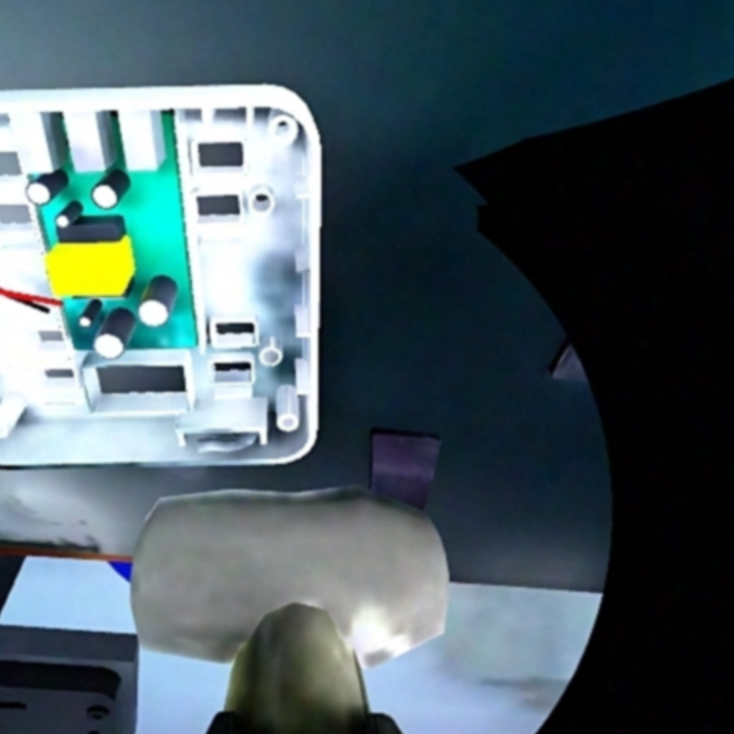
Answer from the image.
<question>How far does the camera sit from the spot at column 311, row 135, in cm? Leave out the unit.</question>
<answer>10.6</answer>
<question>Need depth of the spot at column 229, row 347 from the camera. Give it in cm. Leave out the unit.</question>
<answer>15.0</answer>
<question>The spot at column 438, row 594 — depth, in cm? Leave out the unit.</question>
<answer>11.1</answer>
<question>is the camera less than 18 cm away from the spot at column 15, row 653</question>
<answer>no</answer>
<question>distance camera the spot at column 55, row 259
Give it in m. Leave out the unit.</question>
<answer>0.110</answer>
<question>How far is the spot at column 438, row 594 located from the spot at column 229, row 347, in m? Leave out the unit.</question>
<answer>0.080</answer>
